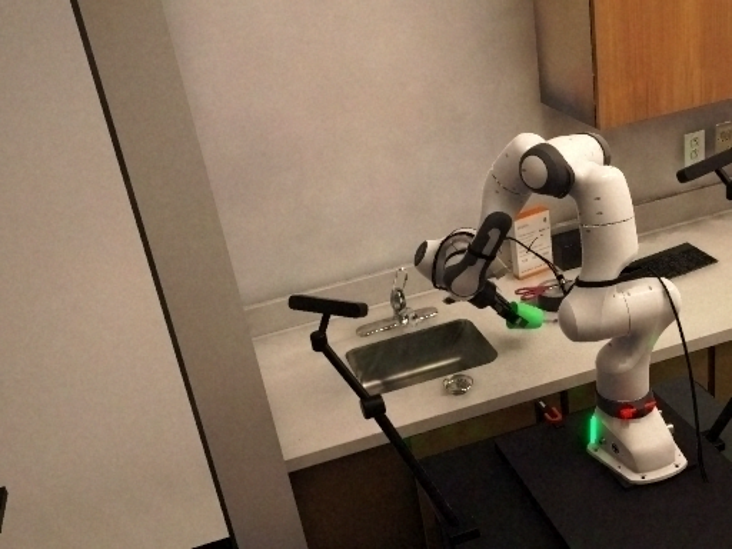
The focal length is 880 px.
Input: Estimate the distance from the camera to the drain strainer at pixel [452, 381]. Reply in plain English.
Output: 2.24m.
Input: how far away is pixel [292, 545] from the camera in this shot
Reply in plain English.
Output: Looks like 2.00m.
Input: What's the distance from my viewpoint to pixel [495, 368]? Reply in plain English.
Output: Looks like 2.27m.
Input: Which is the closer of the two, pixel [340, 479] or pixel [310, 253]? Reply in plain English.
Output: Pixel [340, 479], by the look of it.
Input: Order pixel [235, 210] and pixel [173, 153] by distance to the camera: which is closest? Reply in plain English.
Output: Pixel [173, 153], I think.
